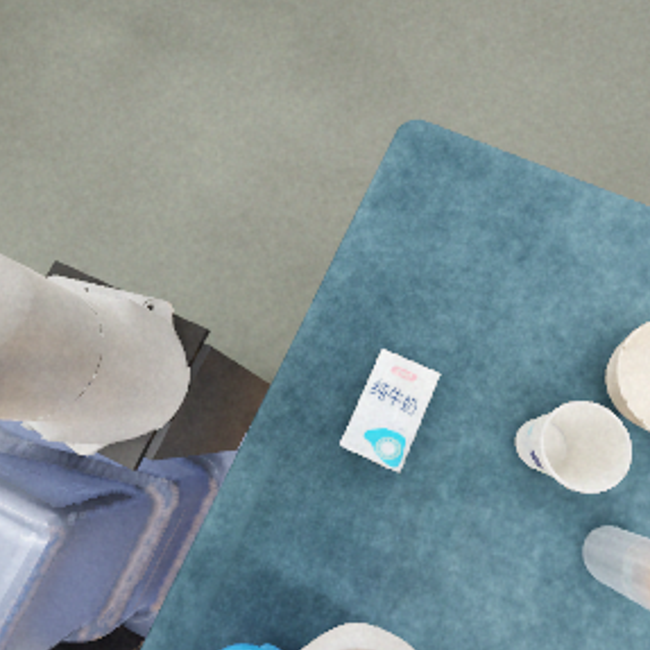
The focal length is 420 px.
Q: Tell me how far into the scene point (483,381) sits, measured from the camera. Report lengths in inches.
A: 17.6
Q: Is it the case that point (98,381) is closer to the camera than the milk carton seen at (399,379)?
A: Yes.
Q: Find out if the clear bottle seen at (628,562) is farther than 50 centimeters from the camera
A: No.
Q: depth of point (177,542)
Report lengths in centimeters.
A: 71.4
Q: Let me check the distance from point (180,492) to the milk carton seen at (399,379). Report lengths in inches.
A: 17.1
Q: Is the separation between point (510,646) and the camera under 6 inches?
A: No.
